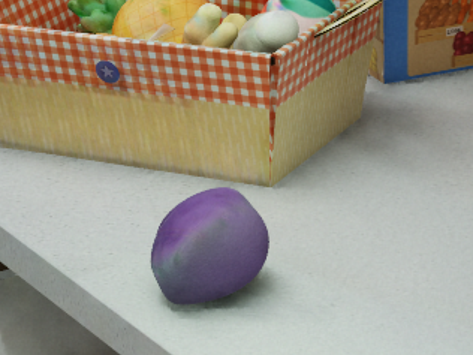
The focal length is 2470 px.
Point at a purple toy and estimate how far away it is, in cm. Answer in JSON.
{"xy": [202, 228], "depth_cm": 144.3}
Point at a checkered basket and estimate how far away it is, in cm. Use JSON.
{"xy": [156, 128], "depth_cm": 165.4}
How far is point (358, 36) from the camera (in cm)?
170.5
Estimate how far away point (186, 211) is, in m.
1.460
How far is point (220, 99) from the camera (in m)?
1.614
